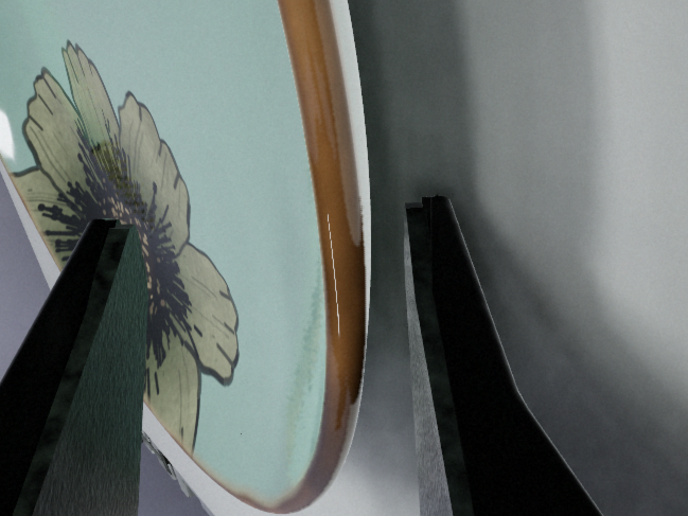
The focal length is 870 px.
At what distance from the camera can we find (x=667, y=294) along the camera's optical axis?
0.079 metres

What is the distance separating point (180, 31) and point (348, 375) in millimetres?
67

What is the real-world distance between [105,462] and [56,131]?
0.487ft

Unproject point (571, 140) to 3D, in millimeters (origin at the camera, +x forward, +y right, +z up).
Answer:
(81, 21, 11)

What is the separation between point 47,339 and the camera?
8.1 cm

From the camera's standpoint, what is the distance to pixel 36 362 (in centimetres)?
7.9

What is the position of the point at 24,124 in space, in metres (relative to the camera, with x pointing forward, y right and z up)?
(0.224, -0.083, 0.035)

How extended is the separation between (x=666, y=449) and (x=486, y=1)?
49mm

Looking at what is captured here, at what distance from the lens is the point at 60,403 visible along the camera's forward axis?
76 mm

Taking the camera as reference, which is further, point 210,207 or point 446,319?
point 210,207

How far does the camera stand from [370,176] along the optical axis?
0.116 meters

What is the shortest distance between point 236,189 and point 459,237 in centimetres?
5.7

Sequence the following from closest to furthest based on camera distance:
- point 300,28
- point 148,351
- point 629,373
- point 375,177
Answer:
point 300,28, point 629,373, point 375,177, point 148,351

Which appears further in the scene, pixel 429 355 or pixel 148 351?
pixel 148 351

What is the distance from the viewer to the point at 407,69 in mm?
98

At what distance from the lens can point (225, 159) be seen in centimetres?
13.5

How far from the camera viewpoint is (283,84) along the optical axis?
4.11 inches

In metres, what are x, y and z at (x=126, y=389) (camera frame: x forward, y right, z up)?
(0.094, -0.023, -0.014)

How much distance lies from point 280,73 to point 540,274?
0.039 meters

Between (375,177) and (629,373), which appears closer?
(629,373)

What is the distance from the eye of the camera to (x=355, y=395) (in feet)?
0.296

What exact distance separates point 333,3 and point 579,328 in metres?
0.045

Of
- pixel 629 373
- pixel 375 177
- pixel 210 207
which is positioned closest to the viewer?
pixel 629 373
